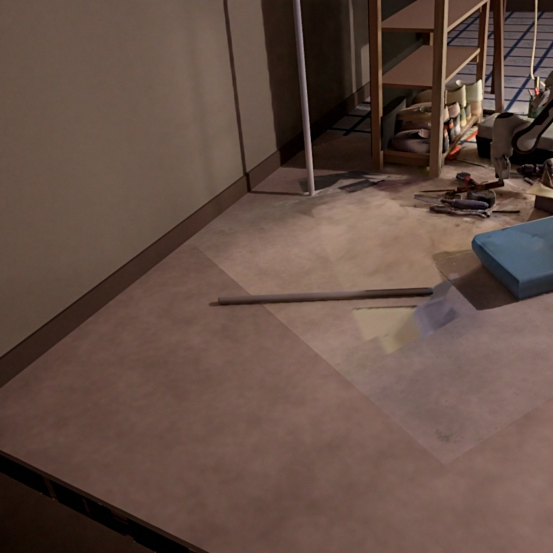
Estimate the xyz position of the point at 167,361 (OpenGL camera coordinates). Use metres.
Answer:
(-0.355, -0.276, -2.121)

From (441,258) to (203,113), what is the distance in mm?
1144

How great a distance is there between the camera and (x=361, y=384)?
1940 millimetres

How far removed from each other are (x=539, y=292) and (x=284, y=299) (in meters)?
0.87

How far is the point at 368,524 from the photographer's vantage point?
1.54 metres

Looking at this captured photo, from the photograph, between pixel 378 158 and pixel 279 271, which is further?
pixel 378 158

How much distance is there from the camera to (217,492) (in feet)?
5.45

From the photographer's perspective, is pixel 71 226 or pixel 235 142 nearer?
pixel 71 226

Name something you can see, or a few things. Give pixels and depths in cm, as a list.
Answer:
- brown pole (377, 294): 228.6 cm

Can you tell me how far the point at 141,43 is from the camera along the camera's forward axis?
92.08 inches

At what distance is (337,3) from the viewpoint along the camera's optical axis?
3.55 m

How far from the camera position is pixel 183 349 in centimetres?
216.4

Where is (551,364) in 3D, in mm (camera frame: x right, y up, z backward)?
(812, -261, -1928)

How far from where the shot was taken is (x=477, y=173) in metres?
3.06

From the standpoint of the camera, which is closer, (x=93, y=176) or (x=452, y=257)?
(x=93, y=176)

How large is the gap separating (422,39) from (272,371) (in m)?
2.26

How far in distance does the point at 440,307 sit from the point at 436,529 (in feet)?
2.87

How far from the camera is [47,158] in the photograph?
2.08 meters
